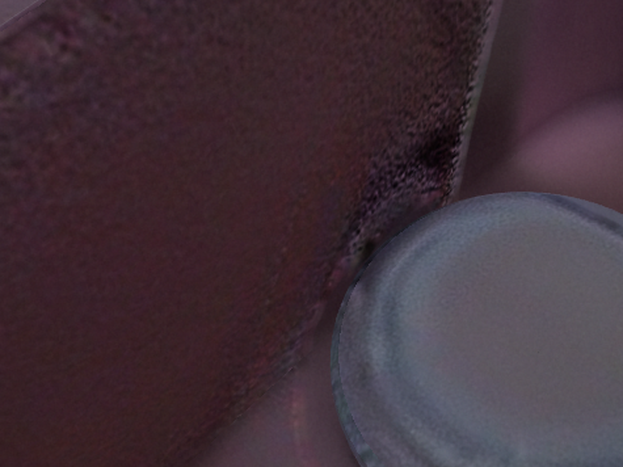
viewer distance to the round compact seen at (529, 312) (inches): 5.3
the spot at (42, 417) depth (inches): 4.6
range the spot at (492, 295) to the round compact seen at (529, 312) (inches): 0.3
the spot at (497, 356) vs the spot at (154, 102) nearer: spot at (154, 102)
